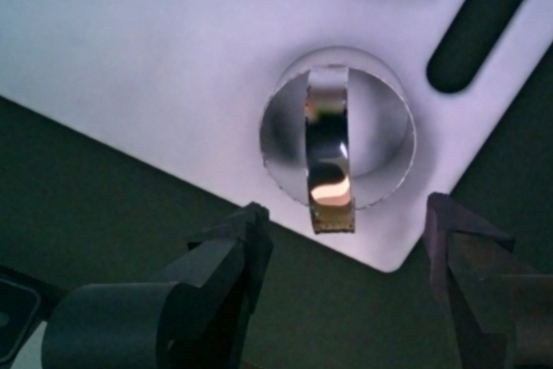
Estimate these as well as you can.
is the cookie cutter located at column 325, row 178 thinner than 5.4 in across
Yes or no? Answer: Yes.
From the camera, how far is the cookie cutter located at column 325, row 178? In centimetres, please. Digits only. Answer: 19.7
